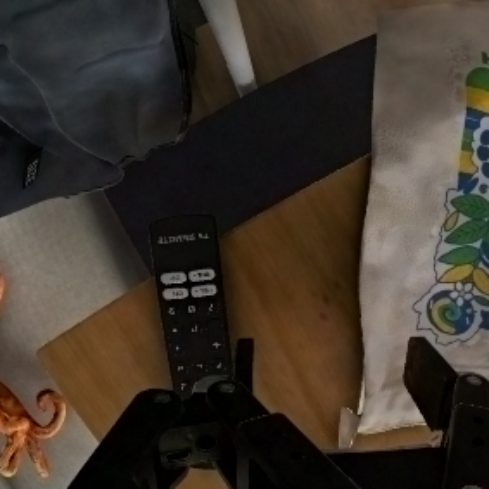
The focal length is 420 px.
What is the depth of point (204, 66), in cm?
106.9
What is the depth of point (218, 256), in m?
0.225
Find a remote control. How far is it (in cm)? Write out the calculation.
Location: (185, 247)
Edges: (159, 310), (225, 302)
Apparent span = sqrt((225 - 159)^2 + (310 - 302)^2) = 66 px
Physical span ≈ 3.7 cm
Depth = focal length * physical span / apparent span = 420 * 3.7 / 66 = 23.5 cm
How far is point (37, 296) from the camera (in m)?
0.791
